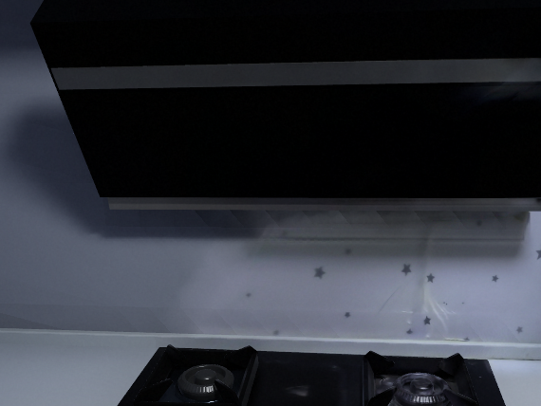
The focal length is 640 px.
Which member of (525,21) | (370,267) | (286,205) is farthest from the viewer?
(370,267)

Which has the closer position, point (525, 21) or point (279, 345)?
point (525, 21)

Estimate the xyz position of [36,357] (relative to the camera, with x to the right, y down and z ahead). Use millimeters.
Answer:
(-553, 366, 1511)

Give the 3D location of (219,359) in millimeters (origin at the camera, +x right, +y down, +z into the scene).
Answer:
(-112, 348, 1404)

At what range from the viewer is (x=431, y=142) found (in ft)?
3.874

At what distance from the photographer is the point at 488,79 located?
1076mm

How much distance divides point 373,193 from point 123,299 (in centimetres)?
66.2

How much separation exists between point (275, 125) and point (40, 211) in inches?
25.82

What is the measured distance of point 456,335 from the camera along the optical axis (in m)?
1.445

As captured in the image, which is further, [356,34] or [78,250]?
[78,250]

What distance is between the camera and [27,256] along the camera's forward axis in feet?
5.082

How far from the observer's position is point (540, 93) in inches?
42.80

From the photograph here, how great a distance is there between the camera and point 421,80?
3.580ft

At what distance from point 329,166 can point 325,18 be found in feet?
0.993

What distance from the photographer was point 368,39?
105.3 cm

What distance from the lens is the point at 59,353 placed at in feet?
5.011

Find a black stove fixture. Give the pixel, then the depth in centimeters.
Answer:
(373,361), 134.1 centimeters

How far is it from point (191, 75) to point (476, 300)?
793 mm
